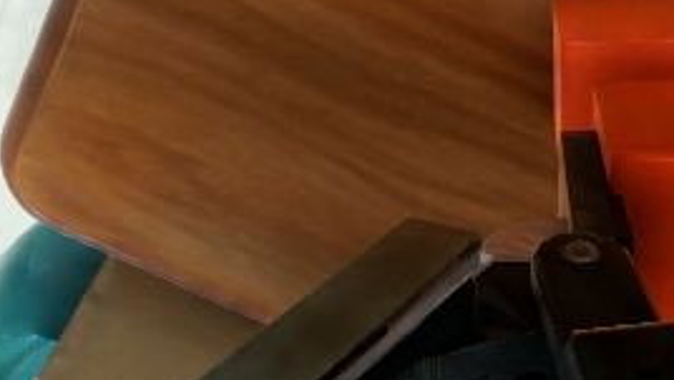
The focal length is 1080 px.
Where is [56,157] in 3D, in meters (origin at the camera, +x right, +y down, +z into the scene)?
(-0.059, -0.007, 0.237)

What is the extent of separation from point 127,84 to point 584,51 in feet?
0.319

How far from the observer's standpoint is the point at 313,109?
0.223 meters

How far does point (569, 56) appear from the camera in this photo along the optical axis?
17.9cm

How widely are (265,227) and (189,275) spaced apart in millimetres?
22

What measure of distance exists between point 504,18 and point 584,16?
2.3 cm

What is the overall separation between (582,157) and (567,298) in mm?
44

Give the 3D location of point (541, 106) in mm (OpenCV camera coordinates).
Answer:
(42, -17, 216)

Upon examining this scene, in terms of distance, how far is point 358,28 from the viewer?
21.4cm

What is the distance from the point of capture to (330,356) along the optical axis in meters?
0.104

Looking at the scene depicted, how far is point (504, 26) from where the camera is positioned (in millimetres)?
209

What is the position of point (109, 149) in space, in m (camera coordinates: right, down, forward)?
(-0.047, -0.009, 0.234)

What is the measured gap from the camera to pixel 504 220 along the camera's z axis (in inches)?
9.00

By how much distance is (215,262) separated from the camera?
24.3cm

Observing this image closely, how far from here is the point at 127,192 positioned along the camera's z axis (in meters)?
0.238

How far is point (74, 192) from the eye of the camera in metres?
0.240
